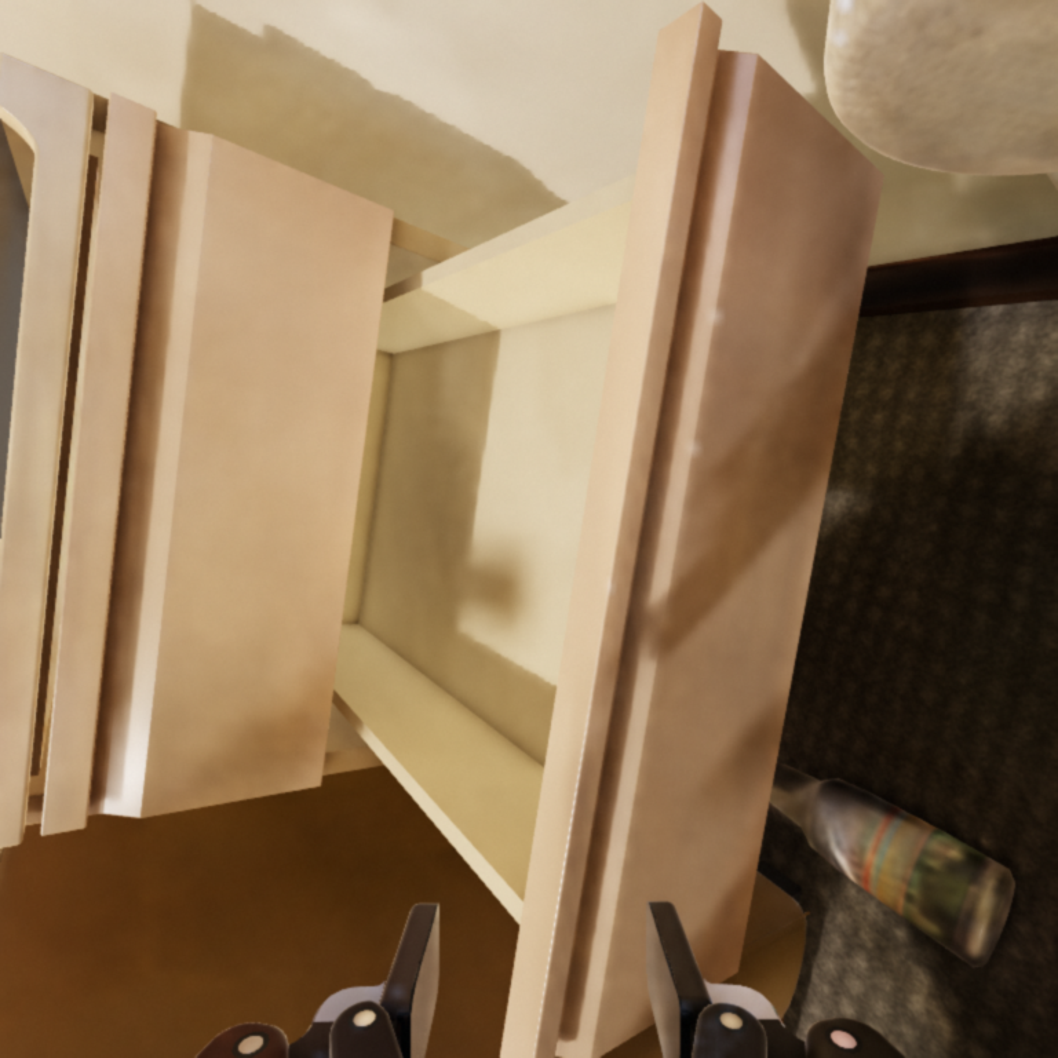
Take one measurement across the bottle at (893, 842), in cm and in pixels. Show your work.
True size ≈ 8.5 cm
Opposite edges: (863, 889), (912, 815)
Apparent size = √((912 − 863)² + (889 − 815)²) = 89 px
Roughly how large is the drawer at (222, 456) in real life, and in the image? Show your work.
True size ≈ 38.3 cm
Opposite edges: (190, 808), (251, 150)
Apparent size = √((251 − 190)² + (808 − 150)²) = 661 px
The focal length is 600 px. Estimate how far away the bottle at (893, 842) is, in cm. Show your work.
Distance = focal length × true size ÷ apparent size = 600 × 8.5 ÷ 89 = 57.3 cm
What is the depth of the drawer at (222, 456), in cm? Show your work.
Distance = focal length × true size ÷ apparent size = 600 × 38.3 ÷ 661 = 34.8 cm
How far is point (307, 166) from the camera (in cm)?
55.4
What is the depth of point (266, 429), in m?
0.355
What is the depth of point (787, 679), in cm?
28.4
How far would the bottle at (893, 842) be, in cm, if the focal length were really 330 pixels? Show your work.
Distance = focal length × true size ÷ apparent size = 330 × 8.5 ÷ 89 = 31.5 cm
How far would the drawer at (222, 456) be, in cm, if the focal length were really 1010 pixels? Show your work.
Distance = focal length × true size ÷ apparent size = 1010 × 38.3 ÷ 661 = 58.5 cm
